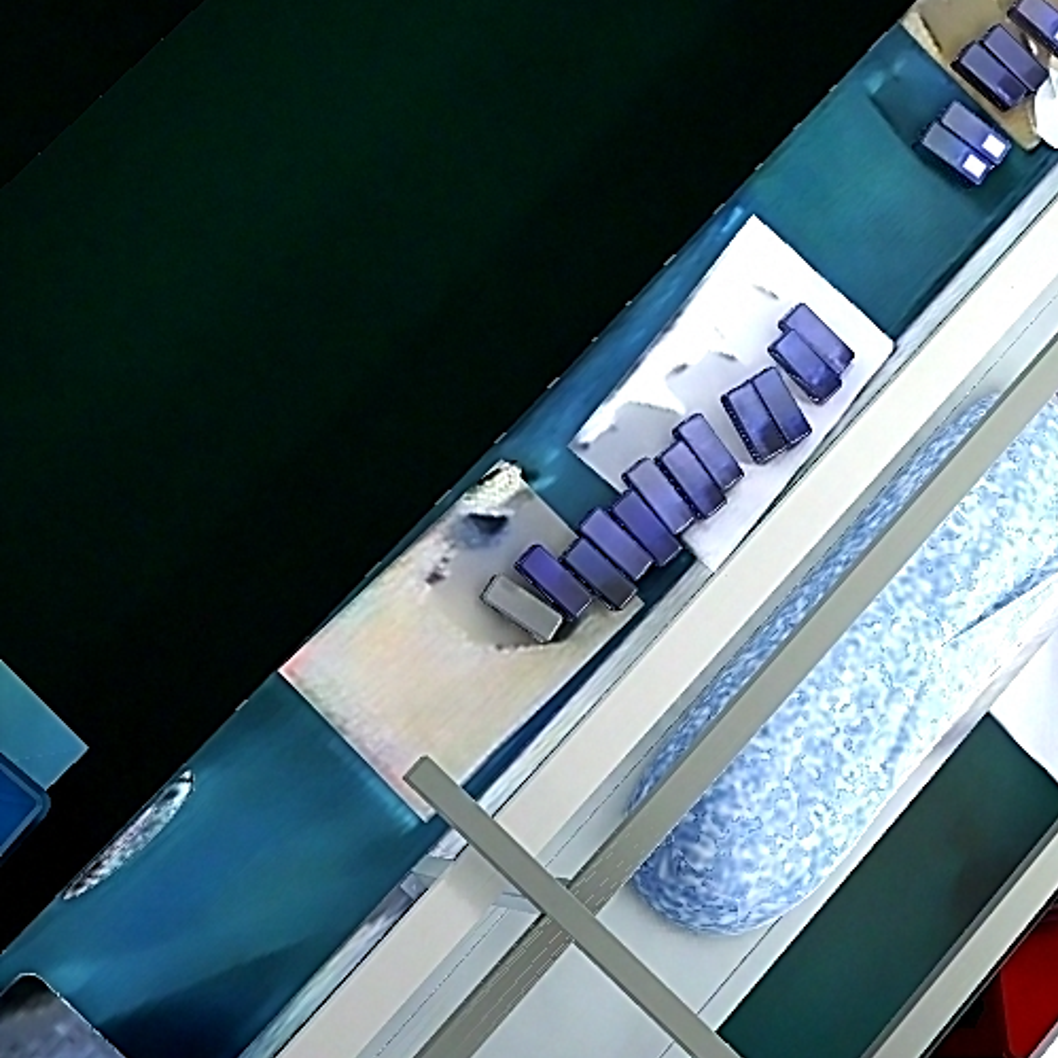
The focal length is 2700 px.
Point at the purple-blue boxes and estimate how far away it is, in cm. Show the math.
Position in the image: (545, 573)
Opposite edges: (523, 552), (582, 611)
Size in pixels = sqrt((582 - 523)**2 + (611 - 552)**2) = 83 px
True size ~ 14.4 cm
Depth = focal length * true size / size in pixels = 2700 * 14.4 / 83 = 468.4 cm
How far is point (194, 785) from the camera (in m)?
4.496
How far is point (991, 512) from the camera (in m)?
4.293
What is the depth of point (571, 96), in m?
5.696
